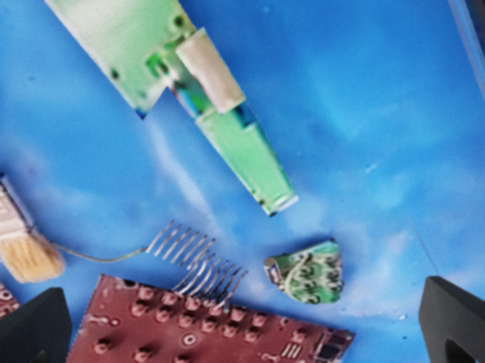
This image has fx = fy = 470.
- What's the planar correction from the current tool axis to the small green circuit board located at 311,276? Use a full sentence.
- Aligning the claw with the small green circuit board located at 311,276 in gripper coordinates takes 39mm to the right and 86mm down.
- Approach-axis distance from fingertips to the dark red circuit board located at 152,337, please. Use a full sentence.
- The along-axis distance from the fingertips to the dark red circuit board located at 152,337 works out to 97mm.
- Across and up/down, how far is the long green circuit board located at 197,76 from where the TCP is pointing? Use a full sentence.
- To aim the arm at the long green circuit board located at 197,76, jog it 15mm to the left and 33mm up.
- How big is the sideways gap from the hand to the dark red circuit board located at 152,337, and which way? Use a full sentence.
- The arm's lateral step to align the jaws with the dark red circuit board located at 152,337 is 48mm to the left.
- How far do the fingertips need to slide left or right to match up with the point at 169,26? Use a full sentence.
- Lining my fingers up with the point at 169,26 takes a sideways move of 25mm to the left.
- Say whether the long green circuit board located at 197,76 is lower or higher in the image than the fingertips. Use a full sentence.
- The long green circuit board located at 197,76 is higher in the image.
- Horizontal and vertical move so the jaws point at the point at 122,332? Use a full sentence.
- The lateral and vertical move bringing the gripper in line with the point at 122,332 is 63mm to the left and 110mm down.
